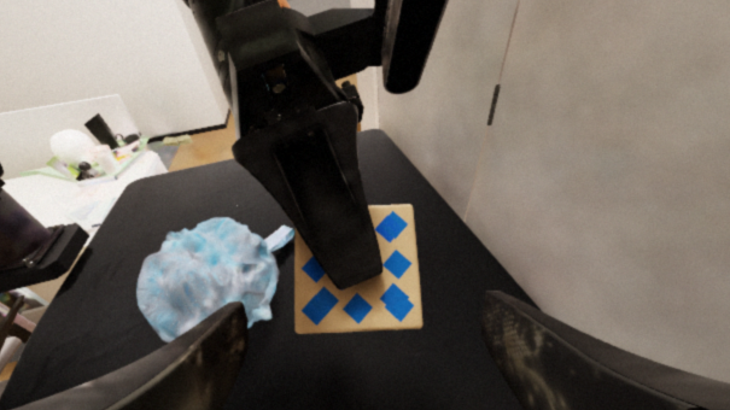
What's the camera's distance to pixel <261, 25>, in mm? Pixel <261, 25> sits about 85 mm away.
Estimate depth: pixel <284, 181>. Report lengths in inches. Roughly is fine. 4 in from the camera.
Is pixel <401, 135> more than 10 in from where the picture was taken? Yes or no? Yes.
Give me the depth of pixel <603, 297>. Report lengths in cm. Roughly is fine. Approximately 25 cm.
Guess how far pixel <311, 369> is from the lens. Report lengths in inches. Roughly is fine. Estimated at 11 in.
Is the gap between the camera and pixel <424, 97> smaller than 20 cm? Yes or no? No.
